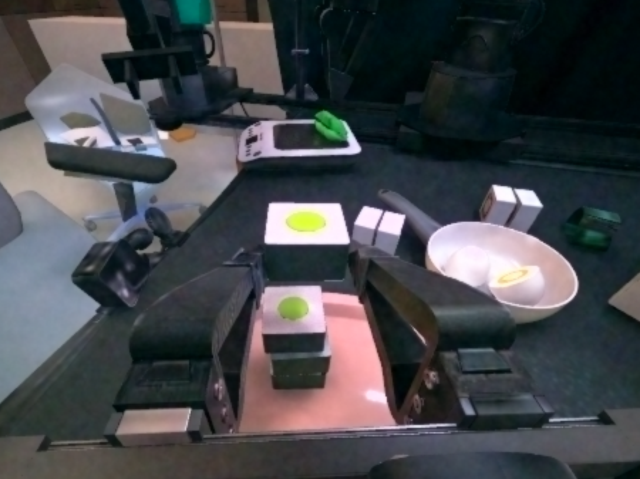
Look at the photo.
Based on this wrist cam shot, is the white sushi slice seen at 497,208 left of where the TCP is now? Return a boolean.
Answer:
False
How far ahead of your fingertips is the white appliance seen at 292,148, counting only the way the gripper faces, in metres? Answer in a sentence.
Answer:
Counting only the direction the gripper points, the white appliance seen at 292,148 is ahead of the jaw tips by 0.336 m.
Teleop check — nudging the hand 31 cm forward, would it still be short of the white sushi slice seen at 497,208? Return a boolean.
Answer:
False
